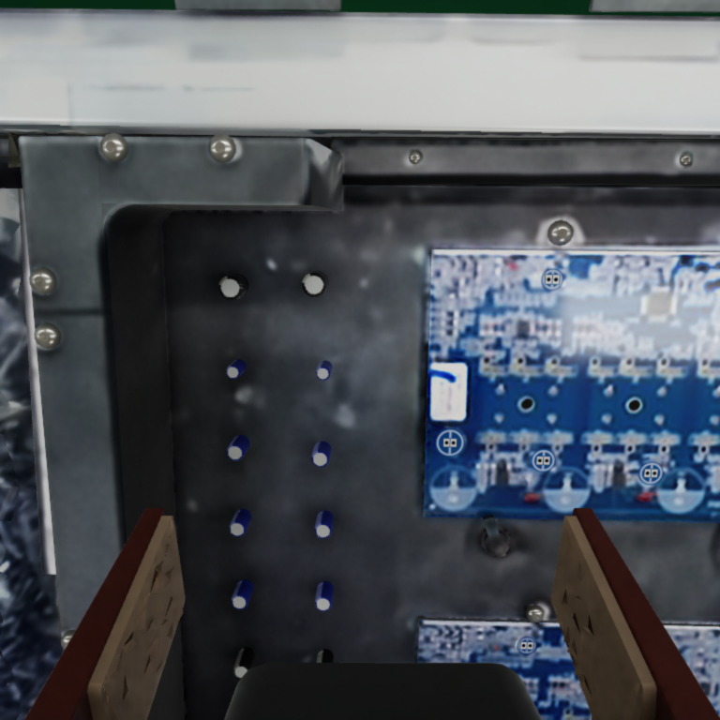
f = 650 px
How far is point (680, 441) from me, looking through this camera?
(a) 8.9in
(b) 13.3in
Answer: a
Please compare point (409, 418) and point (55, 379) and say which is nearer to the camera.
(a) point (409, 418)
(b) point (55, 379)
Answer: b
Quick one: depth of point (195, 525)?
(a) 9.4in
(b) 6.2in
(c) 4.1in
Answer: a
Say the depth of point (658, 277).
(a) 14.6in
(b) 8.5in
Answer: b
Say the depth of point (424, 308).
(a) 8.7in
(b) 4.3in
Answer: a
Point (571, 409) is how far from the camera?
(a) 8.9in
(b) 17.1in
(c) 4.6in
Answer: a
